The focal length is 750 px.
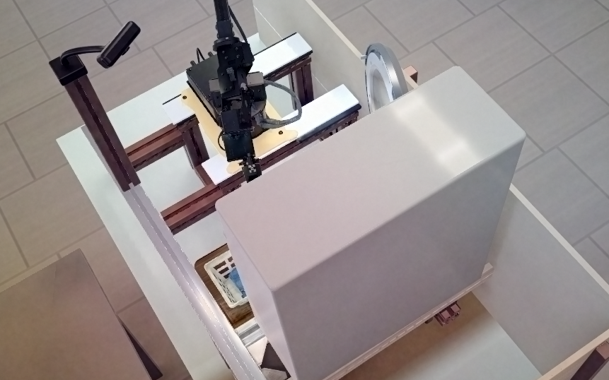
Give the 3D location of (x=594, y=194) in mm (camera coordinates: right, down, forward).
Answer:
(928, 15, 2399)

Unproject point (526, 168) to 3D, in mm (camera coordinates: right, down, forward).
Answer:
(731, -71, 2467)

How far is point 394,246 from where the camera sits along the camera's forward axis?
0.970 meters

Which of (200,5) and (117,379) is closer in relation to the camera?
(117,379)

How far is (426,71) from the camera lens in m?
2.703

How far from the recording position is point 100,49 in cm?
113.2

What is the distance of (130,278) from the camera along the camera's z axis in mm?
2368

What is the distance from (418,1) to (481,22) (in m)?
0.255

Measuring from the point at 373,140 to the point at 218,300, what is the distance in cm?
55.6

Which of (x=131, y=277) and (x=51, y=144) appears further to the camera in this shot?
(x=51, y=144)

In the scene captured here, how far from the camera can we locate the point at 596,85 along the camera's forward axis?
261.6cm

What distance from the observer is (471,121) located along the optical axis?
952 millimetres

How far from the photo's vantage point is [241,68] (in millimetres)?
1199

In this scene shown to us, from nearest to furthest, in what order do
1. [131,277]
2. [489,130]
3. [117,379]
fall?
1. [489,130]
2. [117,379]
3. [131,277]

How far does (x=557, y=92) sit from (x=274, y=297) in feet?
6.618

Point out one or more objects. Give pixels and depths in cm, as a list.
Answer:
- basket (213, 262): 134.9 cm
- washing machine (401, 234): 95.3 cm

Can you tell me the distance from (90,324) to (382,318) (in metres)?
0.651

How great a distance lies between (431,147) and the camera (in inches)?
36.83
